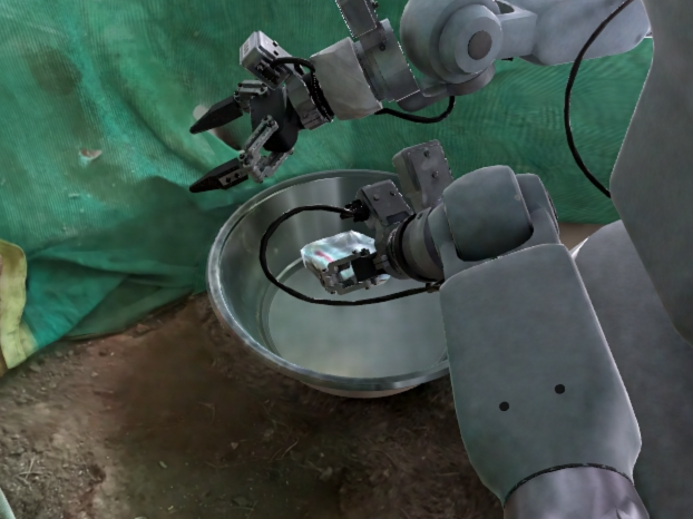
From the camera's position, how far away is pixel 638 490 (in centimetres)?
59.5

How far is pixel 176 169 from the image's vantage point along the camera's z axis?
1072 mm

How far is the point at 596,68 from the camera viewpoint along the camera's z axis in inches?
40.12

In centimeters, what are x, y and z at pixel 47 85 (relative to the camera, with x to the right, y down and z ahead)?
(-41.1, -24.0, 96.1)

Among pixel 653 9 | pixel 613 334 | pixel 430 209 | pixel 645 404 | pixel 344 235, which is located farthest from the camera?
pixel 344 235

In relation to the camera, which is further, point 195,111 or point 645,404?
point 195,111

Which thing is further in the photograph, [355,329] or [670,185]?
[355,329]

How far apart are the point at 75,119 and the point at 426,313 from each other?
58.8cm

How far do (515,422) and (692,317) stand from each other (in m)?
0.162

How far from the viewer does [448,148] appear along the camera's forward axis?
112.4 centimetres

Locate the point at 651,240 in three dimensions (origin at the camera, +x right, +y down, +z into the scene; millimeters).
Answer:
(222, -14, 494)

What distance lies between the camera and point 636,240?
51.8cm

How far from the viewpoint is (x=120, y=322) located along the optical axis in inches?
40.22

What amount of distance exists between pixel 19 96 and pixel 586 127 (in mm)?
842

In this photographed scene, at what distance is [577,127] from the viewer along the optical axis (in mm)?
1093

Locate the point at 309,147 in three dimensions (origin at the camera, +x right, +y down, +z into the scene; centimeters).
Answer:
(-5.9, -17.7, 108.9)

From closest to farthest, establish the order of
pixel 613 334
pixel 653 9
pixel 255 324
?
pixel 653 9, pixel 613 334, pixel 255 324

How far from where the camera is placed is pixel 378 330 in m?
1.027

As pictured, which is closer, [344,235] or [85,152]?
[344,235]

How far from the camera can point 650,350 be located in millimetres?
677

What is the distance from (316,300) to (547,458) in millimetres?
317

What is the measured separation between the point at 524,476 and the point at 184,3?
29.61 inches

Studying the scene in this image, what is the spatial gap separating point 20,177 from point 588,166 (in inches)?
35.15
